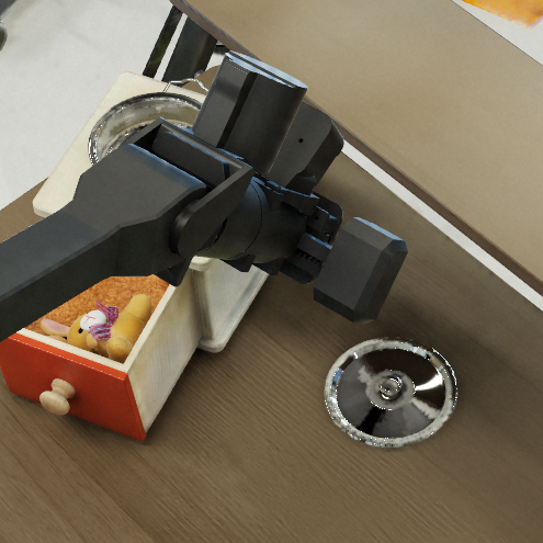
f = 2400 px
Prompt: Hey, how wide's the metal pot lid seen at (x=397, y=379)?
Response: approximately 0.3 ft

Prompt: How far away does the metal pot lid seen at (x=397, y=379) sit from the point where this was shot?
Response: approximately 5.8 ft

